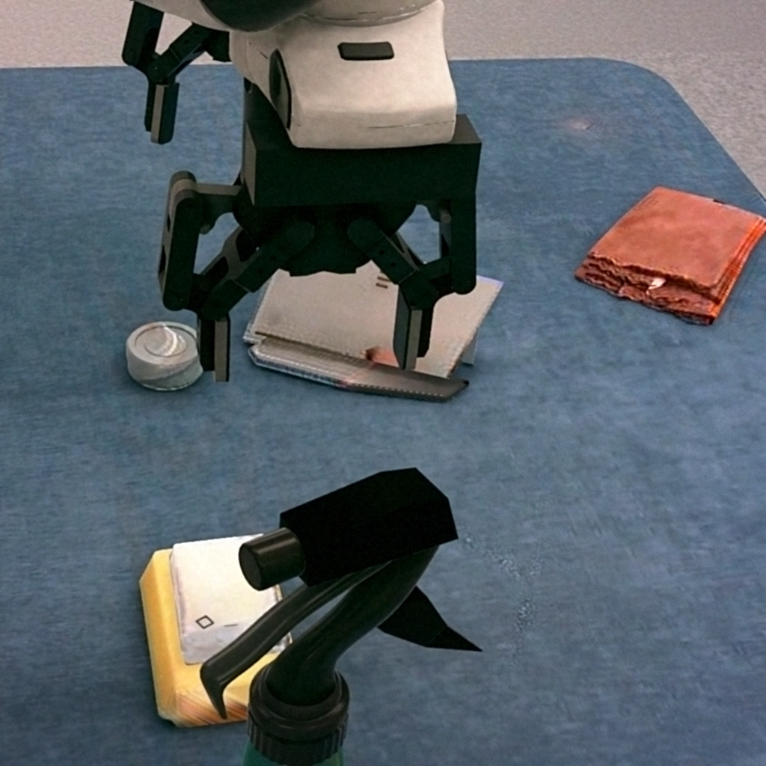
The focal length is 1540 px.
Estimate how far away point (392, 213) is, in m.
0.697
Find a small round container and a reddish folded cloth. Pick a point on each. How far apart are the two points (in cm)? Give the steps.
Small round container: pixel (154, 351), depth ≈ 103.6 cm
Reddish folded cloth: pixel (684, 254), depth ≈ 121.4 cm
Gap in the image plane ≈ 39.9 cm
Depth gap = 121.4 − 103.6 = 17.8 cm
Straight-line distance = √(gap in the image plane² + depth gap²) = √(39.9² + 17.8²) = 43.7 cm
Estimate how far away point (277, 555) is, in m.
0.437
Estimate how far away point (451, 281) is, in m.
0.727
